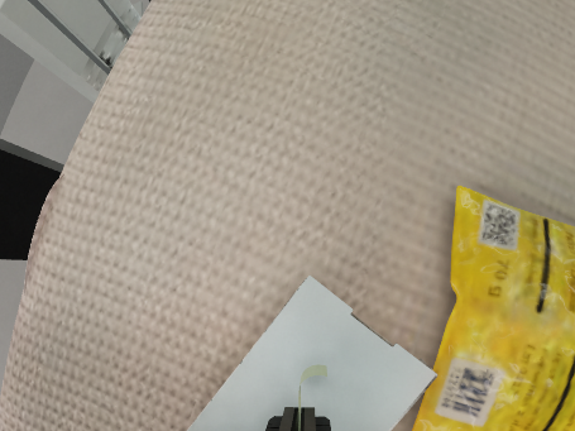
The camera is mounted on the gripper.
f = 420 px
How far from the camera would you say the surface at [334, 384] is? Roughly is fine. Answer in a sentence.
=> The distance from the camera to the surface at [334, 384] comes out to 21cm.
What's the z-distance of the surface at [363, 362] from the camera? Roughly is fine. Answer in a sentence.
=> In this image, the depth of the surface at [363, 362] is roughly 21cm.
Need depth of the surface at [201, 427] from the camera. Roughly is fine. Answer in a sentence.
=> The distance between the lens and the surface at [201, 427] is 21cm.
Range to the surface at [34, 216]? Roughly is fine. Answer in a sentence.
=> The distance from the camera to the surface at [34, 216] comes out to 52cm.
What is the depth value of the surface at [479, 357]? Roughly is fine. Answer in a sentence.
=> From the viewpoint of this photo, the surface at [479, 357] is 22cm away.
